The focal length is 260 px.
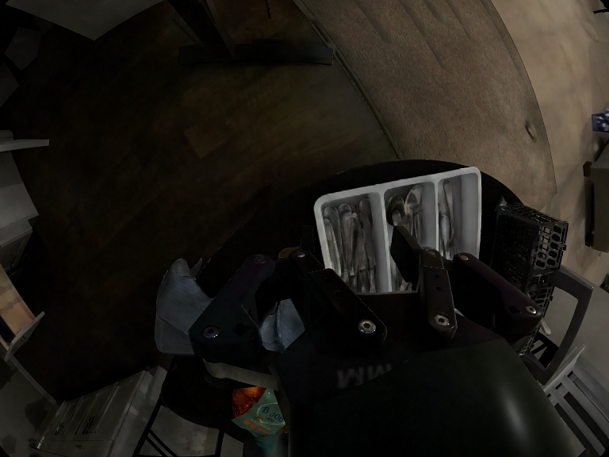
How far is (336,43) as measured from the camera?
0.920 meters

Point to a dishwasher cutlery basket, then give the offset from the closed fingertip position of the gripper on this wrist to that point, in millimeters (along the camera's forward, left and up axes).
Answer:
(551, 270), offset (151, -434, -74)

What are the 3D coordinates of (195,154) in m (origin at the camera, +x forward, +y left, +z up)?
(1.034, 0.480, 0.326)

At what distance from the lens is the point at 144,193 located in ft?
3.486

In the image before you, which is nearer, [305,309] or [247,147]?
[305,309]

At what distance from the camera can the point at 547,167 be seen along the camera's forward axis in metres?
1.178

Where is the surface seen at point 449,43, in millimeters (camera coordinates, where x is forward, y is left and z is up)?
(927, -737, 943)

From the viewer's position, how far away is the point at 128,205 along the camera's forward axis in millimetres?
1069

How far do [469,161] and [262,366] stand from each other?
143.1 centimetres

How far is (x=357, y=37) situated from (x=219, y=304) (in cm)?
123.6

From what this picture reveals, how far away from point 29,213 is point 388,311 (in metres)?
1.928

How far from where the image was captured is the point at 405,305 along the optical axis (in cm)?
9.0

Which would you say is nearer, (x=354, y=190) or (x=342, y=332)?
(x=342, y=332)

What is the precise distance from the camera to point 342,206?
39.2cm

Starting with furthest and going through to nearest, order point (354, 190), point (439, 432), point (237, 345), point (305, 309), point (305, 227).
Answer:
1. point (354, 190)
2. point (305, 227)
3. point (305, 309)
4. point (237, 345)
5. point (439, 432)

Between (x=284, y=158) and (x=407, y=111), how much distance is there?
612 mm

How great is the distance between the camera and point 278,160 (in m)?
1.077

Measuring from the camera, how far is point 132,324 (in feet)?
4.224

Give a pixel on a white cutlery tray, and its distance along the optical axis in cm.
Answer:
(465, 177), 38.6 cm

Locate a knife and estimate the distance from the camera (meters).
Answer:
(342, 213), 0.396 meters
